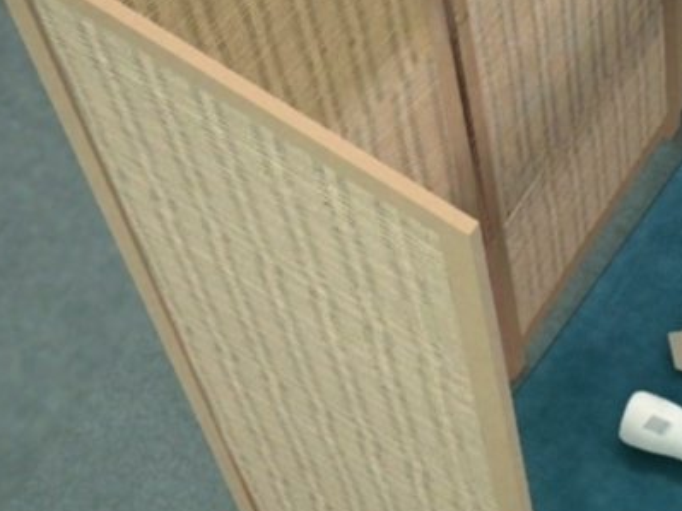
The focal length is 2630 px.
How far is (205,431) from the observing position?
3169mm

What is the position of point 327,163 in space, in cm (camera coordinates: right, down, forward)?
(-1.1, -7.6, 218.2)

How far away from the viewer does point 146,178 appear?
101.07 inches

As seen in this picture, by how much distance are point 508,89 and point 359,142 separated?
1.088ft

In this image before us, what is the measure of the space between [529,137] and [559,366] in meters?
0.498

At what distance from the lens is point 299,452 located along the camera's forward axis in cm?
302.4

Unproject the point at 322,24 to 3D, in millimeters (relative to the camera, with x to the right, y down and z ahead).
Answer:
(-20, -250, 2860)

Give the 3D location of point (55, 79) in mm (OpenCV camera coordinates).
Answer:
(-268, -166, 2485)

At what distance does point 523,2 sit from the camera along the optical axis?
3262 mm

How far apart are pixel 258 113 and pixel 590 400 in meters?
0.987

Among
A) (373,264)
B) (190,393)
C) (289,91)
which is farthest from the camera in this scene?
(190,393)

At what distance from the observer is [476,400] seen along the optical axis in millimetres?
2431

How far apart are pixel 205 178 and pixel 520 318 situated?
142.4cm

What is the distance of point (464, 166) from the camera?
3.356 m

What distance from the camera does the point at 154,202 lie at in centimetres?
261.0

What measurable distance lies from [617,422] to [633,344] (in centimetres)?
10.3

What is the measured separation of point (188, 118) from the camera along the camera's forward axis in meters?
2.348

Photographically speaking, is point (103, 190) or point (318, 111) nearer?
point (103, 190)

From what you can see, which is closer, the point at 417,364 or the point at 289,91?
the point at 417,364

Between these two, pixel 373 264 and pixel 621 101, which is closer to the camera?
pixel 373 264

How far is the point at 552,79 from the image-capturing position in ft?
11.418

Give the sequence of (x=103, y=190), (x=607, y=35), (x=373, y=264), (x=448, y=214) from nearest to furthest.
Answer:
(x=448, y=214), (x=373, y=264), (x=103, y=190), (x=607, y=35)

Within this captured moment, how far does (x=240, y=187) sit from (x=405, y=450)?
0.457m
